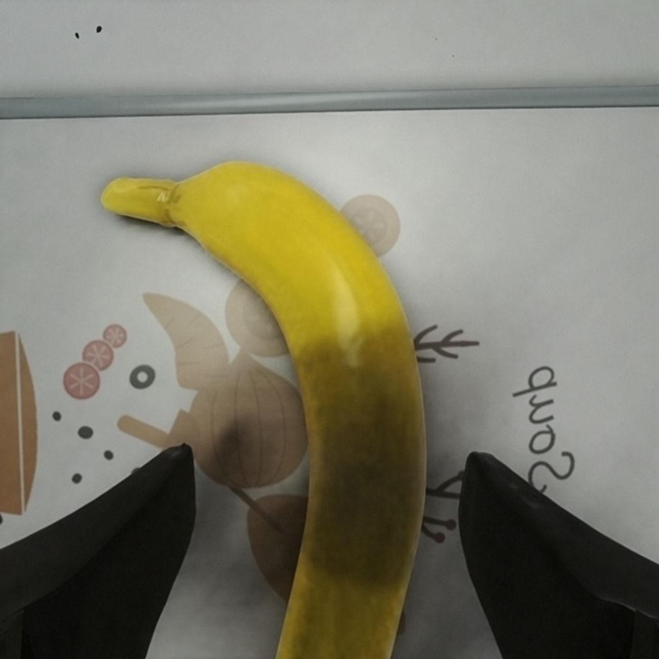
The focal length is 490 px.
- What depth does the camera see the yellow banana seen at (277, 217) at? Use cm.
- That's 12.6 cm.
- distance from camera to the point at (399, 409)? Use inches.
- It's roughly 4.9 in from the lens.
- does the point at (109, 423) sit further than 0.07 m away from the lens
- Yes.
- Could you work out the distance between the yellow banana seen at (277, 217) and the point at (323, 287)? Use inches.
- The distance is about 0.9 in.
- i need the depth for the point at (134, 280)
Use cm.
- Around 15.9 cm.
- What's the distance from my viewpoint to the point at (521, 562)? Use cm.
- I'd say 8.4 cm.
